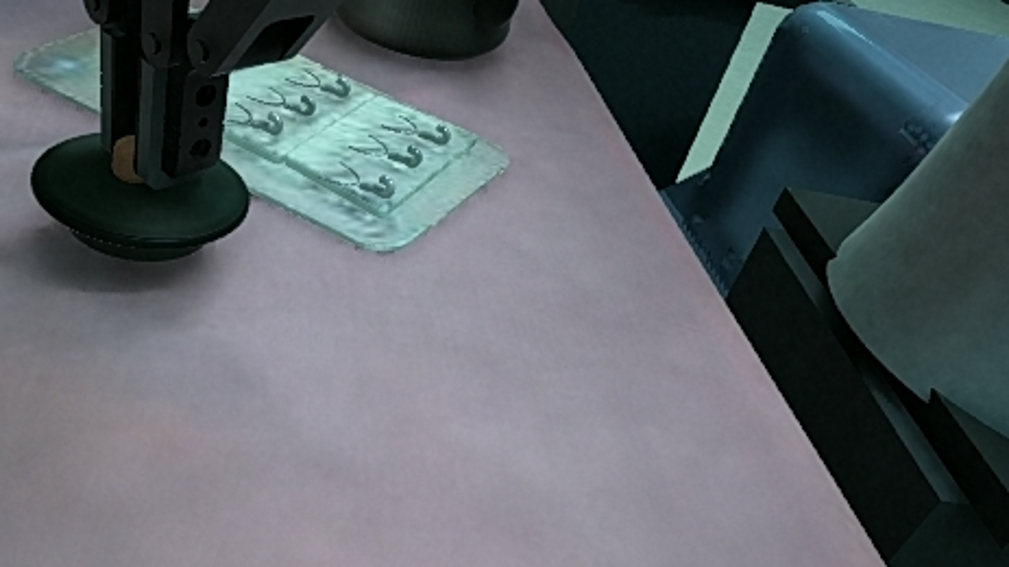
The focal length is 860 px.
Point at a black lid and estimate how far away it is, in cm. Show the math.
Position in the image: (203, 203)
Opposite edges: (30, 172), (239, 226)
Apparent span = √((239 - 30)² + (226 - 172)²) = 216 px
Actual span ≈ 5.8 cm
Distance from the camera = focal length × actual span / apparent span = 860 × 5.8 / 216 = 23.1 cm
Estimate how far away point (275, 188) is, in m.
0.300
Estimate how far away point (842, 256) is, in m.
0.326
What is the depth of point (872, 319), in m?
0.294
